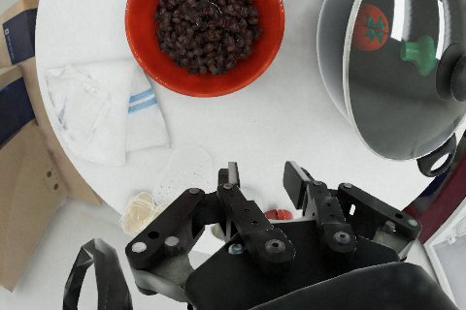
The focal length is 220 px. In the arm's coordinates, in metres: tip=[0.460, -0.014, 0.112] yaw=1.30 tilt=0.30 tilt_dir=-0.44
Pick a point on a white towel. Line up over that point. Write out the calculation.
White towel: pixel (104, 95)
Going straight down, the gripper lands at: (248, 95)
Offset right in the picture ≈ -0.211 m
Offset up in the picture ≈ 0.001 m
Picture right, in the arm's axes = (cos(yaw), sin(yaw)) = (cos(1.30), sin(1.30)) = (0.267, 0.964)
Picture up, in the arm's axes = (-sin(yaw), cos(yaw)) = (-0.964, 0.267)
Move = offset right × picture right + offset up × picture up = -0.211 × (0.267, 0.964) + 0.001 × (-0.964, 0.267) = (-0.057, -0.203) m
New position = tip + move = (0.460, -0.014) + (-0.057, -0.203) = (0.403, -0.217) m
Length of the move = √((-0.057)² + (-0.203)²) = 0.211 m
Already lined up (within 0.02 m)? 0.211 ≥ 0.02, so no
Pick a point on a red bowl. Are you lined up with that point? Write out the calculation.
Red bowl: pixel (163, 72)
Going straight down, the gripper lands at: (248, 95)
Offset right in the picture ≈ -0.100 m
Offset up in the picture ≈ 0.045 m
Picture right, in the arm's axes = (cos(yaw), sin(yaw)) = (cos(1.30), sin(1.30)) = (0.267, 0.964)
Picture up, in the arm's axes = (-sin(yaw), cos(yaw)) = (-0.964, 0.267)
Move = offset right × picture right + offset up × picture up = -0.100 × (0.267, 0.964) + 0.045 × (-0.964, 0.267) = (-0.070, -0.084) m
New position = tip + move = (0.460, -0.014) + (-0.070, -0.084) = (0.390, -0.098) m
Length of the move = √((-0.070)² + (-0.084)²) = 0.109 m
Lined up (within 0.02 m)? 0.109 ≥ 0.02, so no
